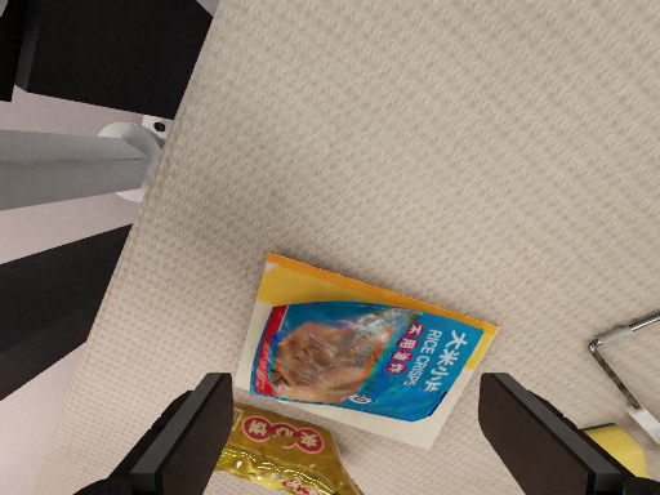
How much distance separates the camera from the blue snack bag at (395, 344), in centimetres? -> 21.9 centimetres
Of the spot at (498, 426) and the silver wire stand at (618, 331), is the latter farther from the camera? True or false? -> True
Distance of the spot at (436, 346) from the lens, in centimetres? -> 22.4 centimetres
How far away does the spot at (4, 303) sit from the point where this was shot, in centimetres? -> 39.7 centimetres
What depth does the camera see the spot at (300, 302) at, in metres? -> 0.237 metres
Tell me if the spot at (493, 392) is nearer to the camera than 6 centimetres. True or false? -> False
